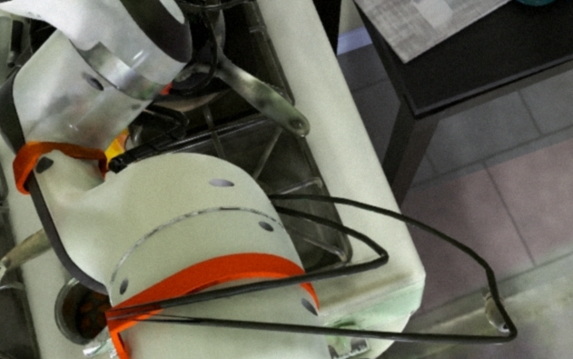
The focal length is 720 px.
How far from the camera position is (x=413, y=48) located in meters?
1.15

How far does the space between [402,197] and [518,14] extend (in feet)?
1.88

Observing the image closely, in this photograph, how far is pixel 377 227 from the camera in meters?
0.89

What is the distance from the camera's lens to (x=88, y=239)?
0.44 meters

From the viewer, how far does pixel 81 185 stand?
0.53m

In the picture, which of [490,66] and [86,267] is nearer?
[86,267]

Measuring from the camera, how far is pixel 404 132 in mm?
1243

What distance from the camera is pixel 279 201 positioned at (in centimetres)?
93.0

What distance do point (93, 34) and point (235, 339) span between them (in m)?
0.31

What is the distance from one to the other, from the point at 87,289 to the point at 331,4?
98.8cm

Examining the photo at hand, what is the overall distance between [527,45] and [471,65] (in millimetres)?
99

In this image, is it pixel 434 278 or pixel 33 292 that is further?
pixel 434 278

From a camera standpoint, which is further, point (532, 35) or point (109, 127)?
point (532, 35)

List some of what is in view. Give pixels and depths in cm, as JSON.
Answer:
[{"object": "grey frying pan", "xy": [18, 255], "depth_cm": 79.7}, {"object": "open can", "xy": [70, 314], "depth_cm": 85.3}]

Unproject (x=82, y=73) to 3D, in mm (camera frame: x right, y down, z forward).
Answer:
(-159, -83, 565)

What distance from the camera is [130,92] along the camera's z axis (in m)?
0.58

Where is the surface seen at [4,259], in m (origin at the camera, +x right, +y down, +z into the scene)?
(-0.311, 0.088, 0.804)

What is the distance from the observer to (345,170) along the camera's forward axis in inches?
36.20
